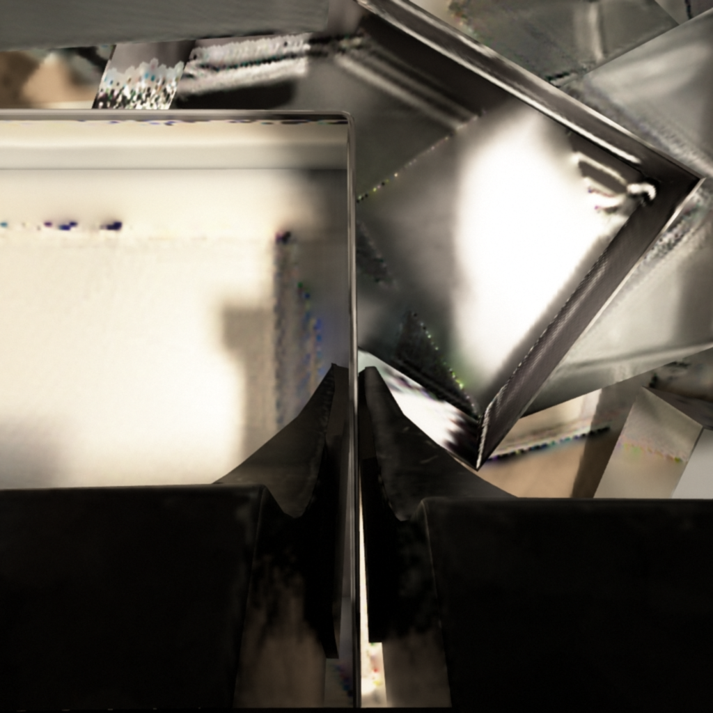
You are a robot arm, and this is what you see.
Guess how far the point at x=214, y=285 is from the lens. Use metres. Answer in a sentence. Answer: Measured from the camera, the point at x=214, y=285 is 0.154 meters away.
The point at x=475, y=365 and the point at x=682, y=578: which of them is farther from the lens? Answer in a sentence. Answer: Ranking the point at x=475, y=365 and the point at x=682, y=578 by depth, the farther comes out as the point at x=475, y=365.
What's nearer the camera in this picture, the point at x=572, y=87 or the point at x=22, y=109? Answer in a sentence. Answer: Of the point at x=572, y=87 and the point at x=22, y=109, nearest the camera position is the point at x=22, y=109.
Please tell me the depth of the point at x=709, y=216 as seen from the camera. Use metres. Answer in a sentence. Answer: The depth at the point at x=709, y=216 is 0.229 meters.
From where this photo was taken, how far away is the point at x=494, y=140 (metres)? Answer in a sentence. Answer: Relative to the camera, the point at x=494, y=140 sits at a depth of 0.232 meters.
